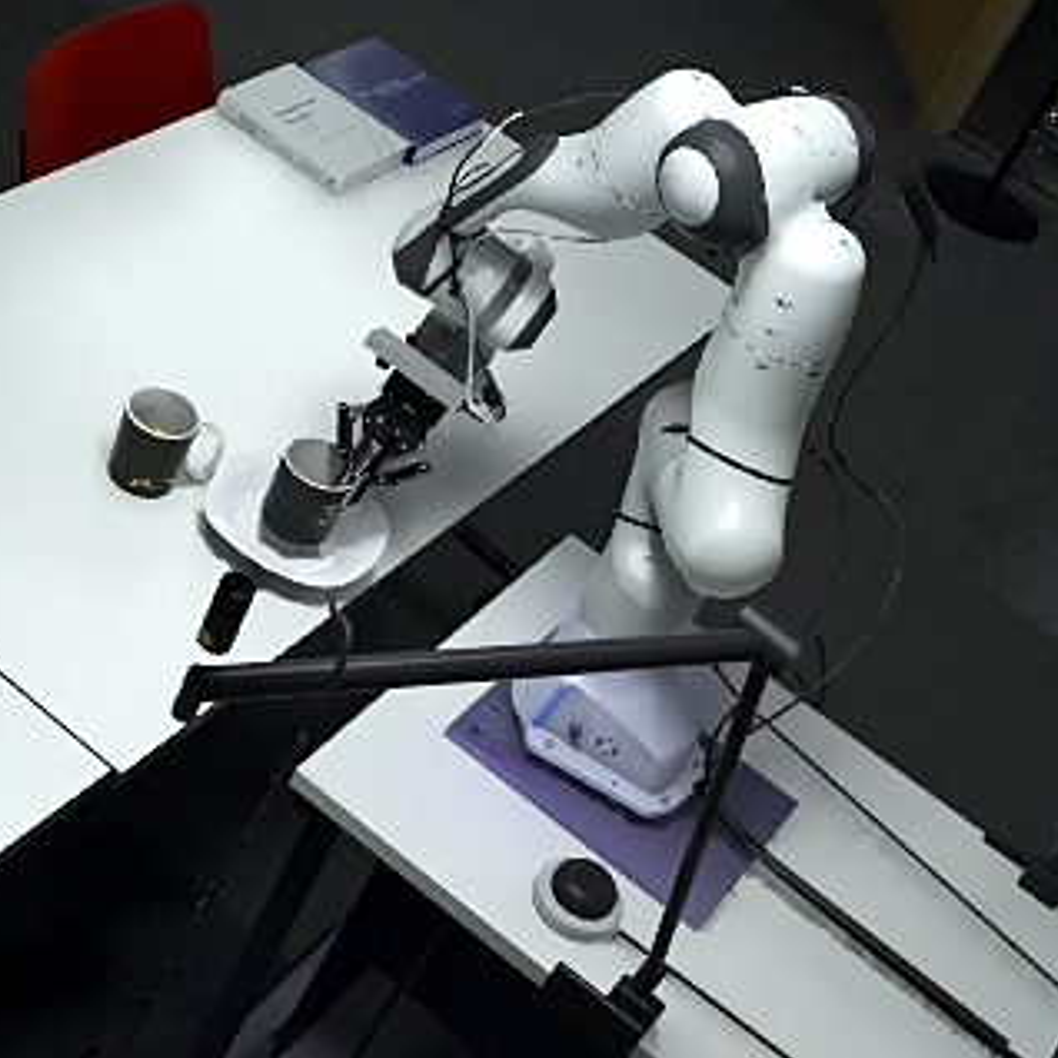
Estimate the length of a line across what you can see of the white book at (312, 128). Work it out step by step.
True size: about 24.2 cm
Opposite edges: (246, 83), (382, 176)
Apparent size = sqrt((382 - 246)^2 + (176 - 83)^2) = 165 px
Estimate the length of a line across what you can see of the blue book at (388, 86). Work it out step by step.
True size: about 23.9 cm
Opposite edges: (346, 47), (454, 146)
Apparent size = sqrt((454 - 346)^2 + (146 - 47)^2) = 147 px
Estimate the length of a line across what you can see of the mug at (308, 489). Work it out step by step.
True size: about 12.6 cm
Opposite edges: (288, 541), (329, 439)
Apparent size = sqrt((329 - 288)^2 + (541 - 439)^2) = 110 px
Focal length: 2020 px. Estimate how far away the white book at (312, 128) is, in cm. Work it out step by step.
Distance from the camera = focal length * true size / apparent size = 2020 * 24.2 / 165 = 296.3 cm
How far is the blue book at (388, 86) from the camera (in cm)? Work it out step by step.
Distance from the camera = focal length * true size / apparent size = 2020 * 23.9 / 147 = 328.4 cm
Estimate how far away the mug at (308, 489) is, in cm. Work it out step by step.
Distance from the camera = focal length * true size / apparent size = 2020 * 12.6 / 110 = 231.4 cm
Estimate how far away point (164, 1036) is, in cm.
269.1
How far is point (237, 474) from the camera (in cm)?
233.9
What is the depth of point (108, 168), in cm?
277.2
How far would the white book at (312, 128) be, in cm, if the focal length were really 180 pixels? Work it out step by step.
Distance from the camera = focal length * true size / apparent size = 180 * 24.2 / 165 = 26.4 cm
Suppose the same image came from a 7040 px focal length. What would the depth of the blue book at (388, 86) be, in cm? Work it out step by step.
Distance from the camera = focal length * true size / apparent size = 7040 * 23.9 / 147 = 1144.6 cm
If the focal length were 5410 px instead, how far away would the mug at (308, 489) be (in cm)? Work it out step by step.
Distance from the camera = focal length * true size / apparent size = 5410 * 12.6 / 110 = 619.7 cm
